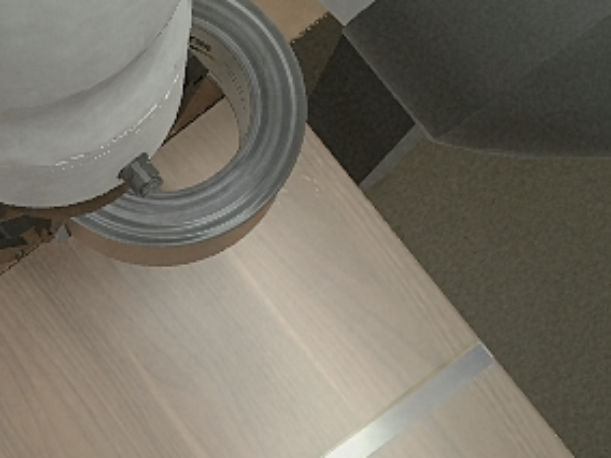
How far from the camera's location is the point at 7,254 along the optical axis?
369mm

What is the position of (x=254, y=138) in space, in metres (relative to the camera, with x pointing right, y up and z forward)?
(-0.024, 0.042, 0.416)

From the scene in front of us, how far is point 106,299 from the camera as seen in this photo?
65.4cm

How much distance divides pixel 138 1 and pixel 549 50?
7.2cm

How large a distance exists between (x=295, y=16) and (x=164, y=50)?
0.322 meters

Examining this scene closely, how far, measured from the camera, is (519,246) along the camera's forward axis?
66.31 inches

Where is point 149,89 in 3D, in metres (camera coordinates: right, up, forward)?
(-0.039, 0.035, 0.219)

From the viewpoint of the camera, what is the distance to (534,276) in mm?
1677

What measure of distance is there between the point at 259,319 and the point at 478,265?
1.047 meters

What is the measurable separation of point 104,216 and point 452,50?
0.833ft

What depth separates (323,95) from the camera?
1273 mm

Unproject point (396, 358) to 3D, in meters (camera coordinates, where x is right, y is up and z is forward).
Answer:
(0.066, -0.096, 0.685)

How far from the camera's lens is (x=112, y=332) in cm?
65.0

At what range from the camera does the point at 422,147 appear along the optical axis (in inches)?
66.62

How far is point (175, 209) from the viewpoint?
1.321 feet

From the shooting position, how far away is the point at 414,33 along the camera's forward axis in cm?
17.7
